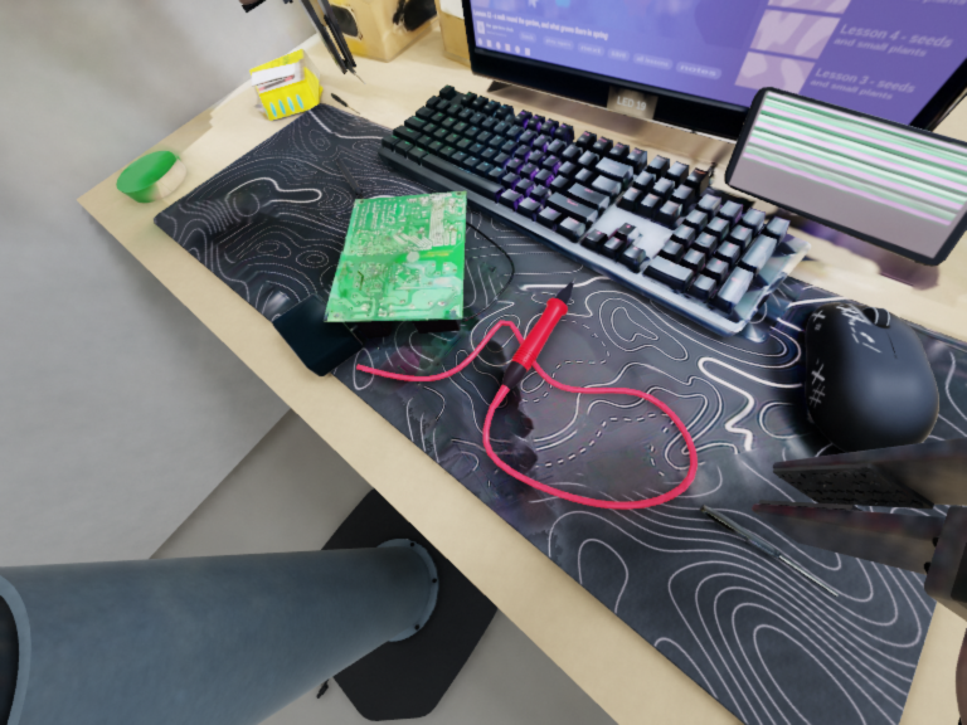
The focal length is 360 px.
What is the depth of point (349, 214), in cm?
42.7
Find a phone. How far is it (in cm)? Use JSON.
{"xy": [898, 210], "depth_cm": 26.2}
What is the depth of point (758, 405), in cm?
26.1
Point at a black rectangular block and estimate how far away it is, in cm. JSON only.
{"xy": [301, 321], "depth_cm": 33.2}
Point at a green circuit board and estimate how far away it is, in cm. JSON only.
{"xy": [418, 247], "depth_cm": 31.9}
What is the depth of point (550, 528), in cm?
24.7
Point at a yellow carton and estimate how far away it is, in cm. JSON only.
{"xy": [296, 71], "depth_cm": 52.9}
